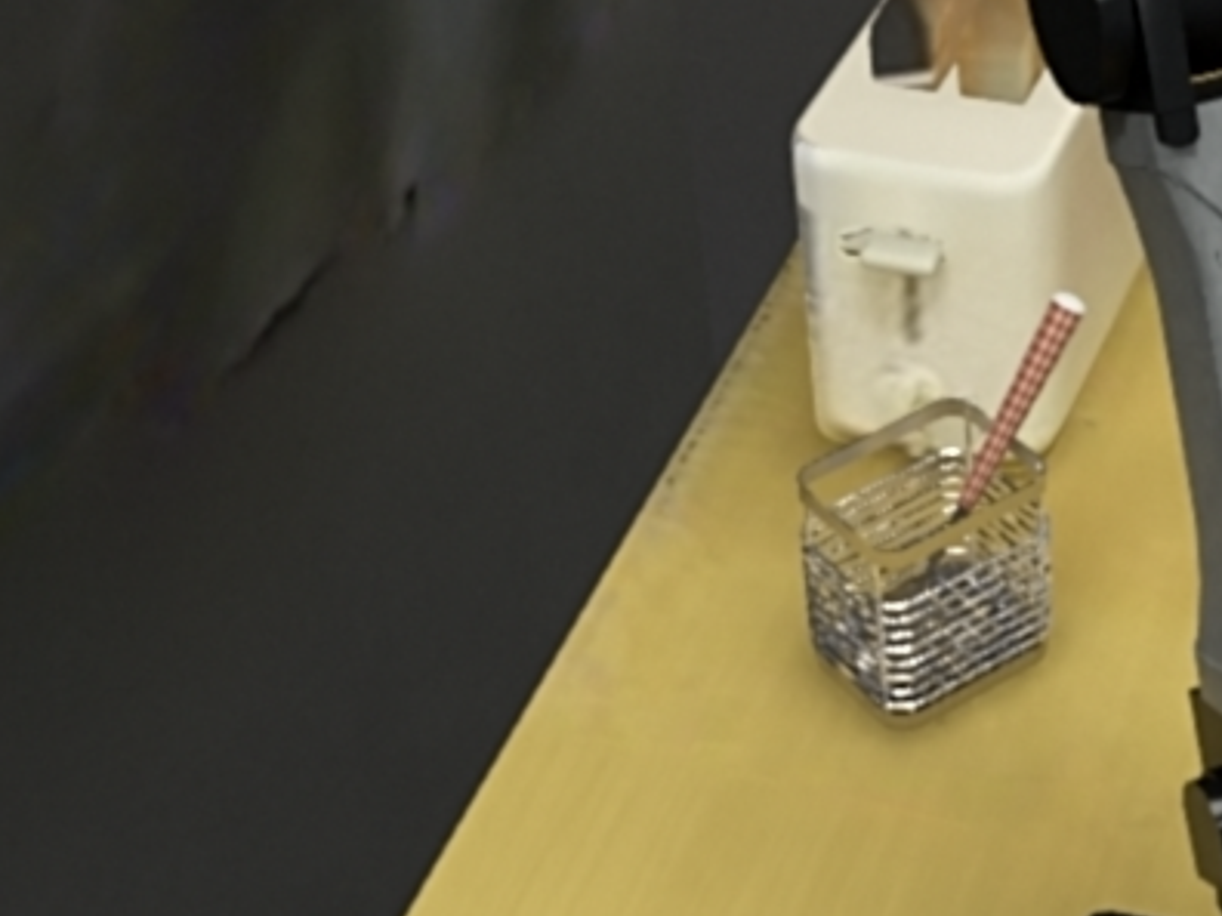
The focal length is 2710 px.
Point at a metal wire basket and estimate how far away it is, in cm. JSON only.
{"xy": [976, 655], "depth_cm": 112.1}
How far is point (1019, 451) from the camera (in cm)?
110.6
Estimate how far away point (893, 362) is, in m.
1.22
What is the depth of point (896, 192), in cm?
115.3
